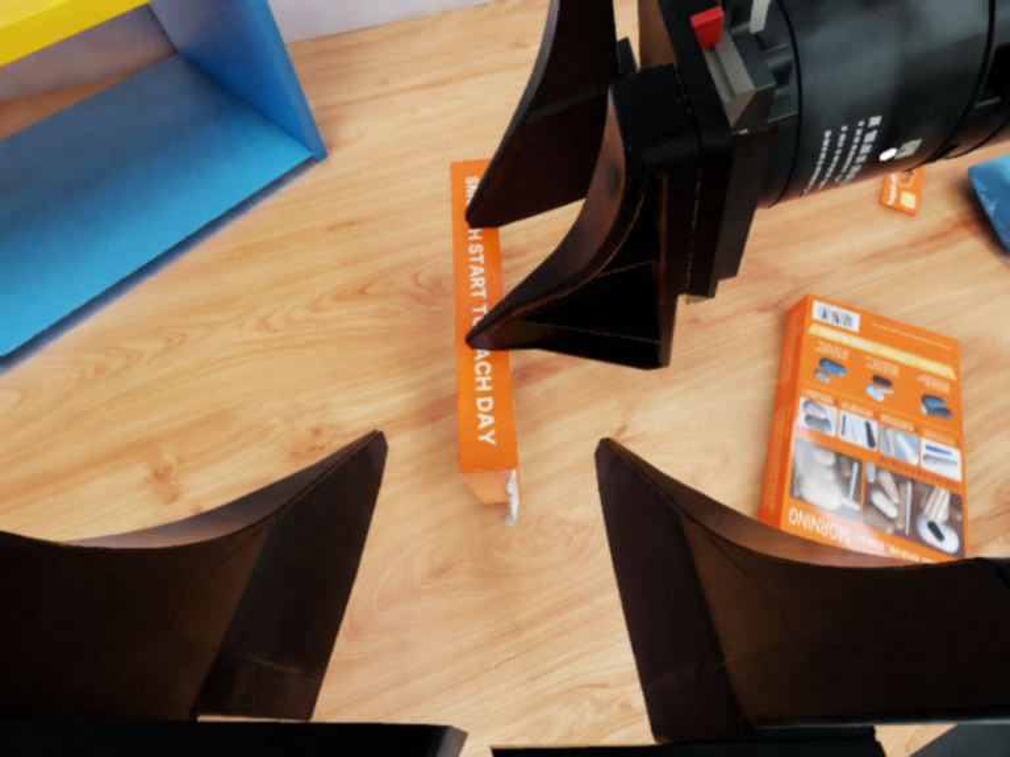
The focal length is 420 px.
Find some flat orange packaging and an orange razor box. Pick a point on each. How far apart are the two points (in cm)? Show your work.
Flat orange packaging: at (894, 191), depth ≈ 37.0 cm
Orange razor box: at (492, 414), depth ≈ 17.5 cm
Difference in the image plane ≈ 38.9 cm
Depth difference = 37.0 - 17.5 = 19.5 cm
Straight-line distance = √(difference in the image plane² + depth difference²) = √(38.9² + 19.5²) = 43.5 cm
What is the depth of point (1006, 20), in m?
0.09
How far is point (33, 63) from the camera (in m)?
0.38
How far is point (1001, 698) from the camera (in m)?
0.03
